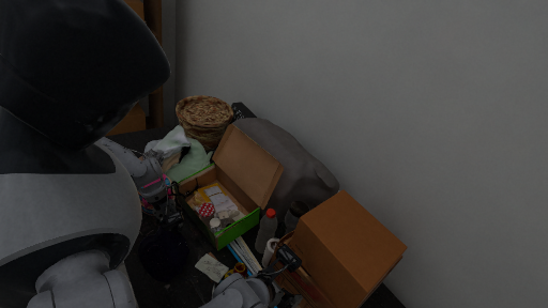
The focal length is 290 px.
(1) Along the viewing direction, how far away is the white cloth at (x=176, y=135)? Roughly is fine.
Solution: around 54 inches
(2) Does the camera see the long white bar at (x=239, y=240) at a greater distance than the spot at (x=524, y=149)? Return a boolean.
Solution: true
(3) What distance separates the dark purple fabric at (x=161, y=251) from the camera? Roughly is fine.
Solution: around 41 inches
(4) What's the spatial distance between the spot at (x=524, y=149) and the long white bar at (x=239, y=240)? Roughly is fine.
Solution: around 37 inches
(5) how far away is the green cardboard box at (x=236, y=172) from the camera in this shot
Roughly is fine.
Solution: around 47 inches
